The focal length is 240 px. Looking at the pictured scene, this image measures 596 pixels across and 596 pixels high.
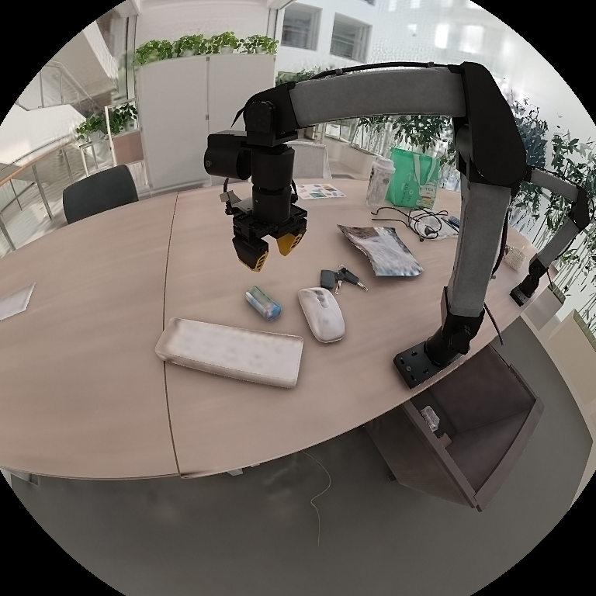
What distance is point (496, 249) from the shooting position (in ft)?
0.71

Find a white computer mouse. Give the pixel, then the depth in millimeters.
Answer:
[317, 313], 429 millimeters

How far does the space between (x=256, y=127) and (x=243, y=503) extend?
3.839 feet

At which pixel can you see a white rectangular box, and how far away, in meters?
(280, 359), 0.365 meters

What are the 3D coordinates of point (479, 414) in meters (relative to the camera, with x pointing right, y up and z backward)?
(0.829, -0.532, -0.763)

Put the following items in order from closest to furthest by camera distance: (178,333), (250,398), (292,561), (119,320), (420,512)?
(250,398)
(178,333)
(119,320)
(292,561)
(420,512)

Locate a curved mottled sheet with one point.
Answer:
[379,245]

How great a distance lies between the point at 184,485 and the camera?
71.6cm

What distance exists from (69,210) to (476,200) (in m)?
1.63

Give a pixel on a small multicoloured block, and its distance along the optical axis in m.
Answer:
(258, 295), 0.463 m

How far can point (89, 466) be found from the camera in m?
0.21

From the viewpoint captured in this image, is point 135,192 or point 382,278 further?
point 135,192

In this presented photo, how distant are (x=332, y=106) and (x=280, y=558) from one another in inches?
51.72

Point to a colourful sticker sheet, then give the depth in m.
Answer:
[302, 189], 0.909 m

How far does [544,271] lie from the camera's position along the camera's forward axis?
49.1cm

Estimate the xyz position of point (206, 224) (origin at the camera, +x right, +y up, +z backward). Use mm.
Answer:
(-281, 226, -672)

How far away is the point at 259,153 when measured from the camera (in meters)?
0.25

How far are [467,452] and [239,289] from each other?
3.275 ft

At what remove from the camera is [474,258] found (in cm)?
23.7

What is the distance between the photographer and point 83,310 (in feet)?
1.34

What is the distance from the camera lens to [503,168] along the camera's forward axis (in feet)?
0.47

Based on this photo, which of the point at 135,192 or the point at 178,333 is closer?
the point at 178,333
